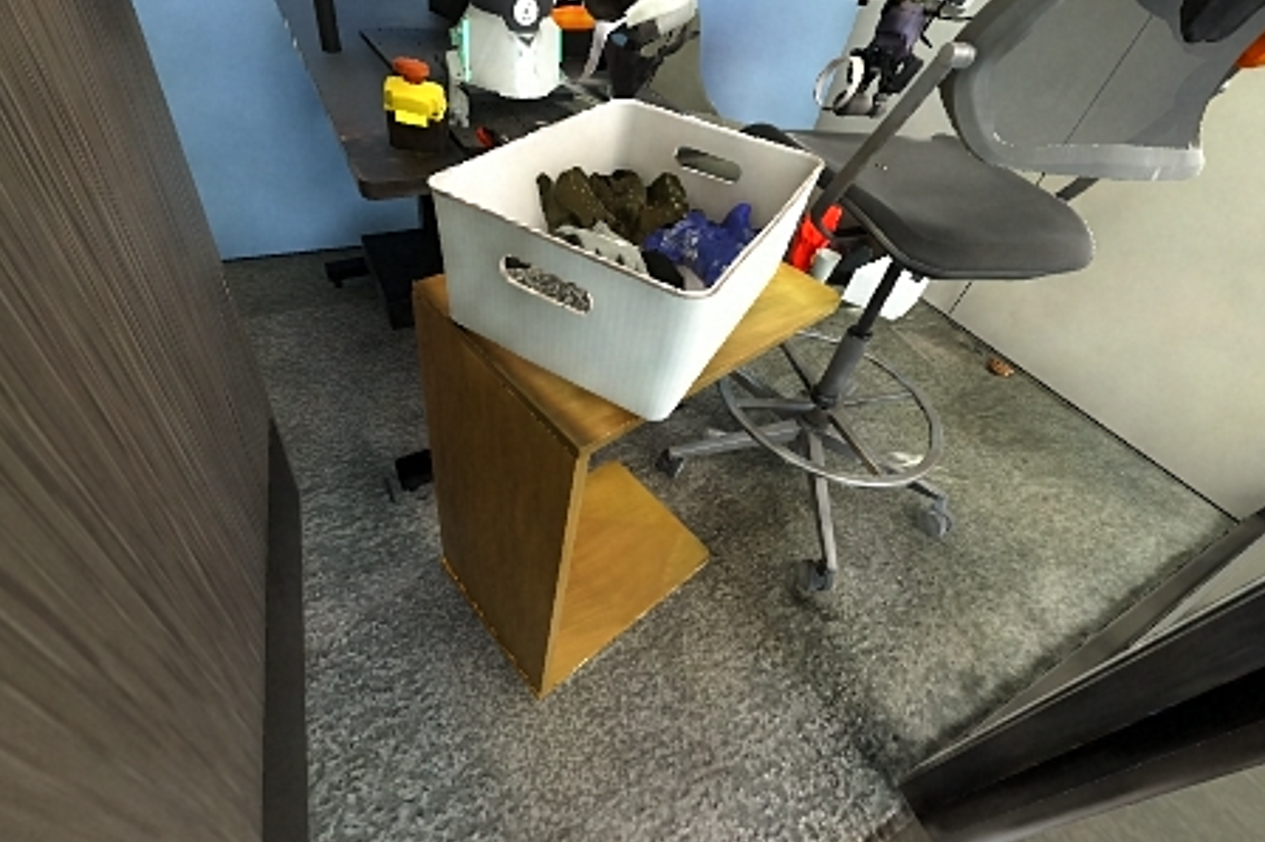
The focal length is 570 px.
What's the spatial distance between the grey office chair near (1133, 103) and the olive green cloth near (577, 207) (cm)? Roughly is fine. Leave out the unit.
66
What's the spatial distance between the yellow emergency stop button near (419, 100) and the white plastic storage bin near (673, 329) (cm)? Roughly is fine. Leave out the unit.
50
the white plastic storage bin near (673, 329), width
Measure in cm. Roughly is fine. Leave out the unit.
33
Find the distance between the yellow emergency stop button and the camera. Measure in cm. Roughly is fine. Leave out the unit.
72
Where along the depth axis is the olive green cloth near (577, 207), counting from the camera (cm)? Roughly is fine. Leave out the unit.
71
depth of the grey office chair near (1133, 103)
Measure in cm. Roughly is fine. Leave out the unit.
66
